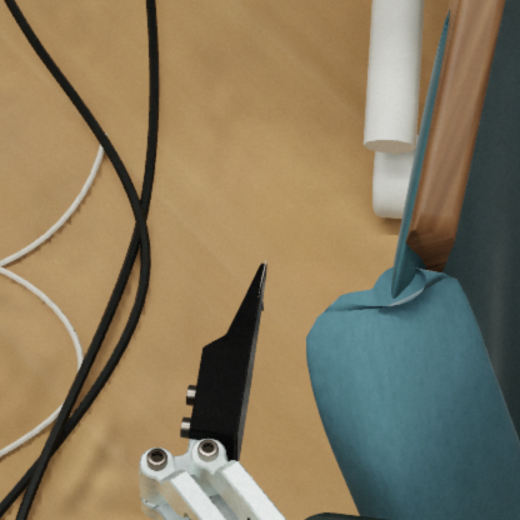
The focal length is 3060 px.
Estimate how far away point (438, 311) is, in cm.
82.0
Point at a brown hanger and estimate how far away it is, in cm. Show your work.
Pixel: (459, 68)
Edges: (437, 87), (484, 97)
Apparent span = √((484 - 437)² + (97 - 87)²) = 48 px
True span ≈ 1.3 cm
Distance from the camera = focal length × true span / apparent span = 3060 × 1.3 / 48 = 82.9 cm
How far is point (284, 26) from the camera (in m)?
2.121
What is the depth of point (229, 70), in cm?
210.2
